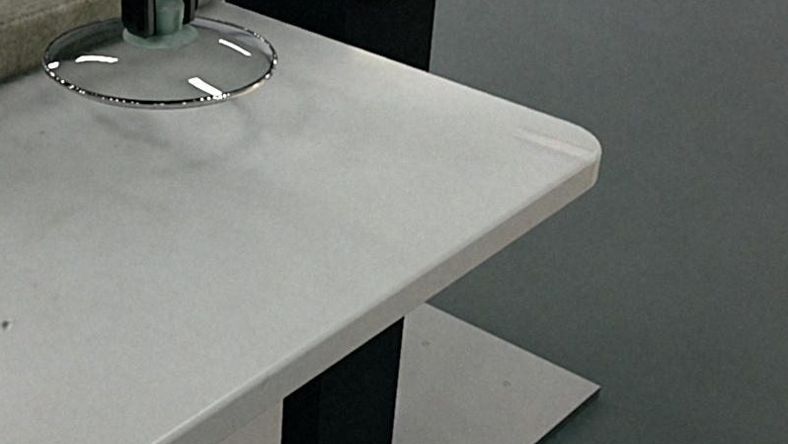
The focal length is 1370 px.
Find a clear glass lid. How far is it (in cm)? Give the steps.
Position in the image: (245, 65)
Opposite edges: (43, 51), (275, 51)
Apparent size = 275 - 43 = 232 px
True size ~ 15.7 cm
Distance = focal length * true size / apparent size = 1370 * 15.7 / 232 = 92.7 cm
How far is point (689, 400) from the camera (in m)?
1.980
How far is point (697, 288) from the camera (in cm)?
225.1
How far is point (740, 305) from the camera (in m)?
2.210
